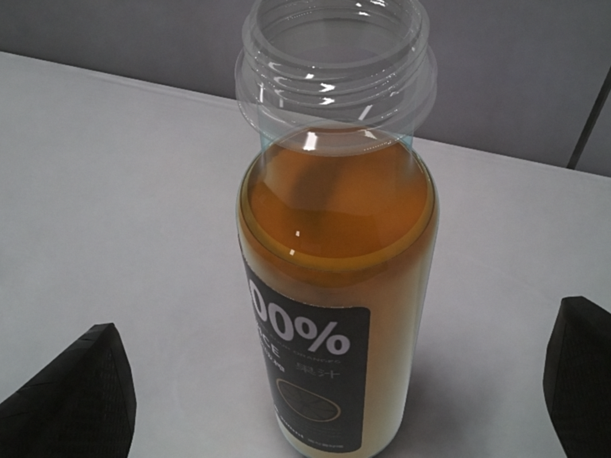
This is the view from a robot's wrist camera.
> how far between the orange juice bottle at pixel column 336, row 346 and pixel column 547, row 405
Approx. 0.063 meters.
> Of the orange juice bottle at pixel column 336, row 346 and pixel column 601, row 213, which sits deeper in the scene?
Pixel column 601, row 213.
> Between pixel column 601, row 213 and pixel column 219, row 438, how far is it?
Approx. 0.216 meters.
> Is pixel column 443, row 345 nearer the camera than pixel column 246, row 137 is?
Yes.
